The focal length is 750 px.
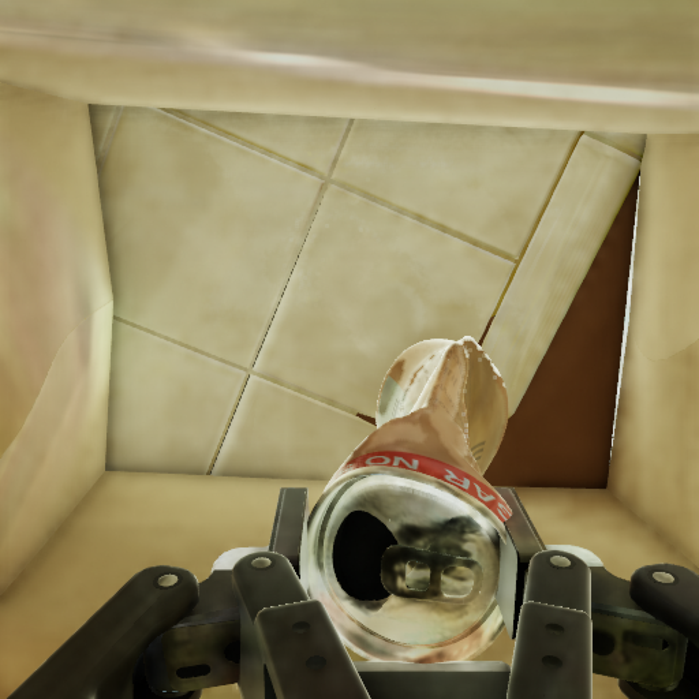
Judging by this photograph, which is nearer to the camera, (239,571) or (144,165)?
(239,571)

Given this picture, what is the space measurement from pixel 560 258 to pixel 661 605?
0.287m

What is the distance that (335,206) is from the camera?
1.298 ft

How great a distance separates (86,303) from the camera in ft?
1.163

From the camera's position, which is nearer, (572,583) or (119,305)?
(572,583)

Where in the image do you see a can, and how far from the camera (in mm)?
(377, 518), 182 mm

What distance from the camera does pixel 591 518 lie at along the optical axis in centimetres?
38.7

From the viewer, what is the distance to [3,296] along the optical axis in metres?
0.228

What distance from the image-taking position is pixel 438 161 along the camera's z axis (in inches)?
15.44

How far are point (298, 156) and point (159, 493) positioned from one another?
192mm

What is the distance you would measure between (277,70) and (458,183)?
229mm

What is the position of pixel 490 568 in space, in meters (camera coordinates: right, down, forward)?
(0.033, 0.052, 0.178)

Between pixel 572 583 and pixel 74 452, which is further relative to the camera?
pixel 74 452

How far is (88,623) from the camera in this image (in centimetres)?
13.2

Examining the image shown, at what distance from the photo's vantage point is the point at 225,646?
146 mm

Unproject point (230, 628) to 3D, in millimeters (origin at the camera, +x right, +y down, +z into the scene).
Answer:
(-23, 54, 145)

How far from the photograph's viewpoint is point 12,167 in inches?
10.84

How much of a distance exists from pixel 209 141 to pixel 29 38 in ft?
0.779
